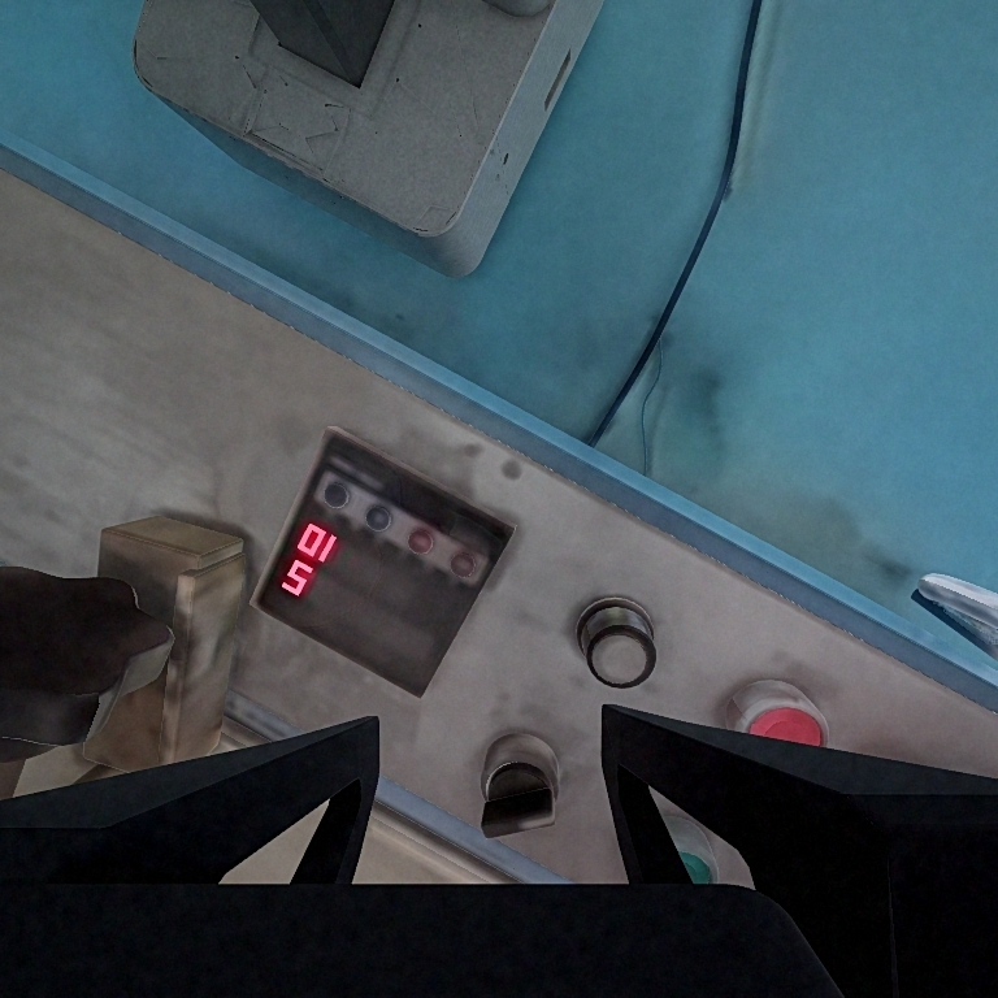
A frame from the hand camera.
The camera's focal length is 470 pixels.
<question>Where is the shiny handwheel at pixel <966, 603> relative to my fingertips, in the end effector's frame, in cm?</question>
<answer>Move the gripper 27.9 cm to the right, 1.5 cm down and 17.0 cm forward.</answer>
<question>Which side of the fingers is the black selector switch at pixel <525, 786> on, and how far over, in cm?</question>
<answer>I'd say 1.1 cm to the right.</answer>
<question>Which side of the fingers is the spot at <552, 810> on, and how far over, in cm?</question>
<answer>I'd say 2.0 cm to the right.</answer>
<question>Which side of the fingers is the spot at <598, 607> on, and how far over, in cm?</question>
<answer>I'd say 3.7 cm to the right.</answer>
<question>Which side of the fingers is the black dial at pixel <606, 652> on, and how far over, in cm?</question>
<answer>I'd say 3.7 cm to the right.</answer>
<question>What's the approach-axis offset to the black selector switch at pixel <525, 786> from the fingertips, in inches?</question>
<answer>2.2 in more.</answer>
